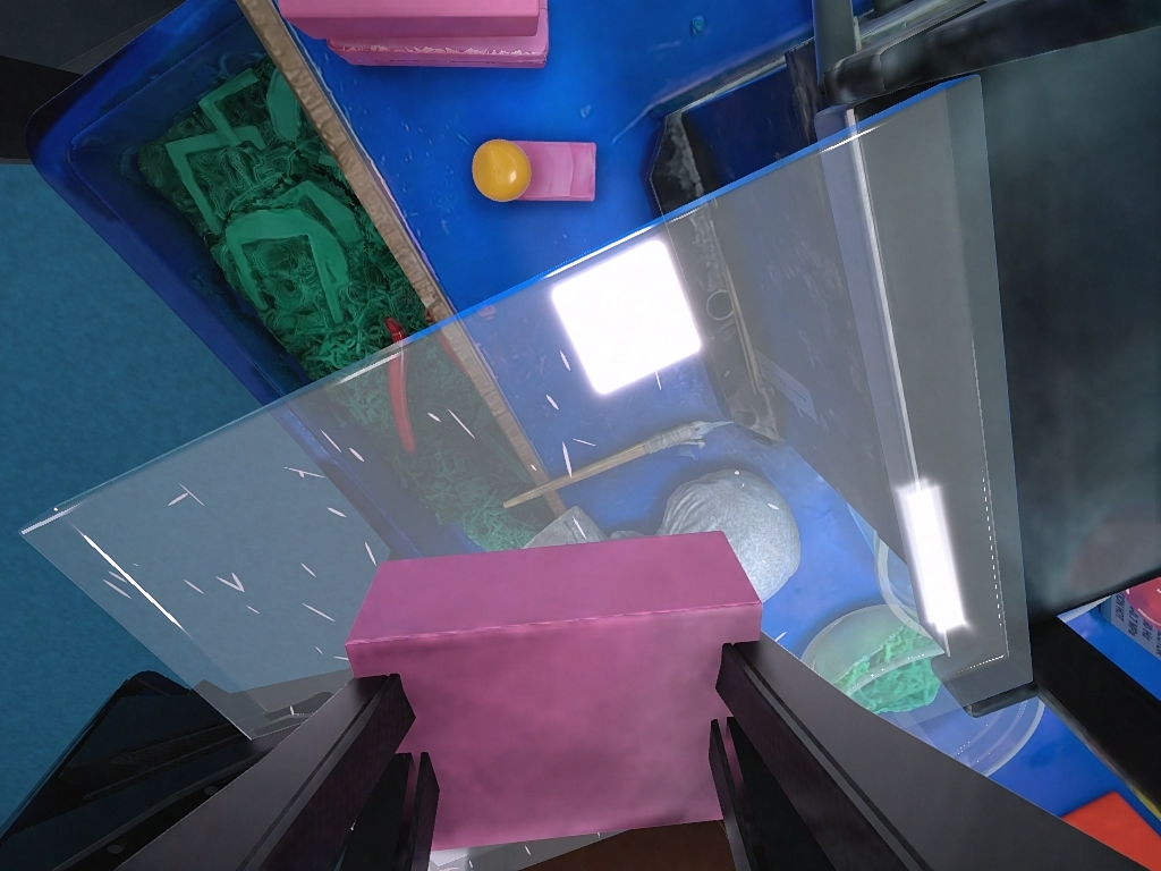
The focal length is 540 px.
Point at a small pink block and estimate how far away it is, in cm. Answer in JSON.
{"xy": [492, 159], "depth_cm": 19.2}
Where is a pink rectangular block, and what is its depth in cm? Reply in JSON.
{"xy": [591, 692], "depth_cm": 7.9}
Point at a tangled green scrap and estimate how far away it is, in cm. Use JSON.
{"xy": [344, 353], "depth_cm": 34.4}
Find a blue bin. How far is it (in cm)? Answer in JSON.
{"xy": [86, 124], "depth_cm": 24.5}
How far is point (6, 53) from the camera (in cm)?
47.2
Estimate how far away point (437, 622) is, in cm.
7.5
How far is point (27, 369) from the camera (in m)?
0.932
